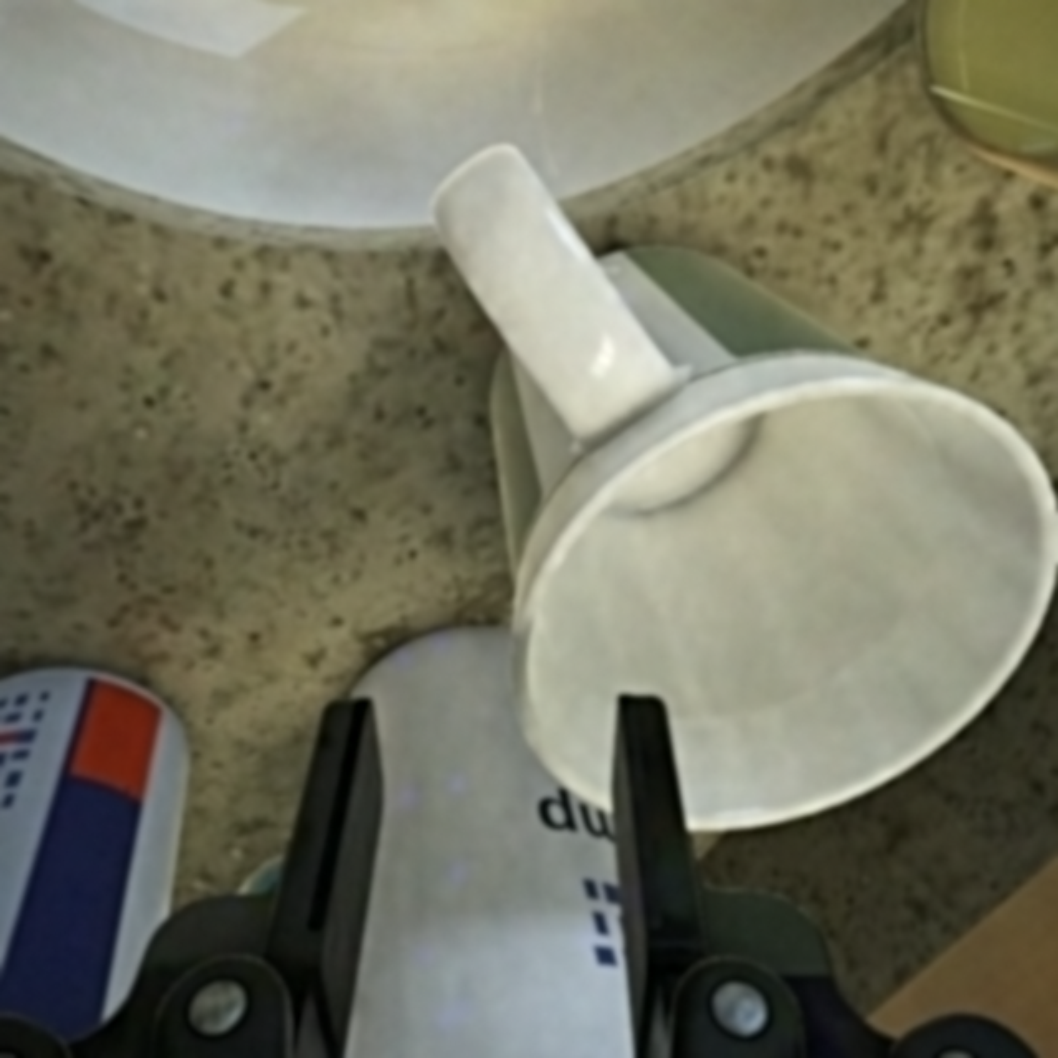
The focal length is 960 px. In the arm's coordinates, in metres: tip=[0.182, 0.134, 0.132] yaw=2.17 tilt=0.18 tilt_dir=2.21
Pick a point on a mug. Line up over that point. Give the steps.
Mug: pixel (696, 463)
Going straight down, the gripper lands at: (422, 378)
Gap right in the picture ≈ 0.068 m
Gap up in the picture ≈ -0.025 m
Picture right, in the arm's axes = (cos(yaw), sin(yaw)) = (cos(2.17), sin(2.17)) = (-0.564, 0.826)
Picture up, in the arm's axes = (-sin(yaw), cos(yaw)) = (-0.826, -0.564)
Move = gap right * picture right + gap up * picture up = 0.068 * (-0.564, 0.826) + (-0.025) * (-0.826, -0.564) = (-0.018, 0.070) m
Goal = tip + move = (0.182, 0.134) + (-0.018, 0.070) = (0.164, 0.204) m
Length of the move = sqrt((-0.018)^2 + 0.070^2) = 0.072 m
Lined up before the move (within 0.02 m)? 0.072 >= 0.02, so no
